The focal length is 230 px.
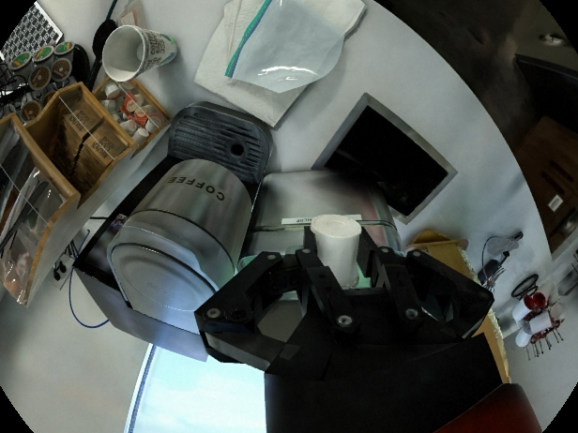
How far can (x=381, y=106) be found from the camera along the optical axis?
1.173 feet

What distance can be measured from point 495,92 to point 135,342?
2.267m

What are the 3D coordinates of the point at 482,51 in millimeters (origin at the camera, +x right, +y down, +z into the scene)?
(1155, -990, 755)

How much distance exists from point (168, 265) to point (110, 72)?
324 mm

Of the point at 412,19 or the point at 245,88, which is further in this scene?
the point at 412,19

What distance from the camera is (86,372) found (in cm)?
40.9

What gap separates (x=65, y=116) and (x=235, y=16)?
1.034 feet

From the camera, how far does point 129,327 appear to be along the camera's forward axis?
294 millimetres

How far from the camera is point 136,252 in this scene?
0.469 ft

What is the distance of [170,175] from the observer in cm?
20.6

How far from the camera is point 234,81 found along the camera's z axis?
1.131 ft

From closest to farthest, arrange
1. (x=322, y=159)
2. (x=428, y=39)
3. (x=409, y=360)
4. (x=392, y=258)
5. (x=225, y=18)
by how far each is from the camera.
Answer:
(x=409, y=360) < (x=392, y=258) < (x=225, y=18) < (x=322, y=159) < (x=428, y=39)

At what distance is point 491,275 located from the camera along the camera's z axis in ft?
1.909

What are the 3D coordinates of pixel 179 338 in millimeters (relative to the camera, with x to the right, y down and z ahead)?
(-158, 176, 272)

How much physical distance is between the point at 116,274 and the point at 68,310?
756mm

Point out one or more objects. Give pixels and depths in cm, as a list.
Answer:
- drip tray (196, 140): 38.2 cm
- white paper towel (243, 98): 36.7 cm
- paper cup (122, 49): 22.9 cm
- wooden condiment organizer (34, 184): 14.0 cm
- clear plastic bag (300, 51): 29.2 cm

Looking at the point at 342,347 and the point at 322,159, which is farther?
the point at 322,159

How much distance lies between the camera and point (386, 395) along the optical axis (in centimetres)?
3.1
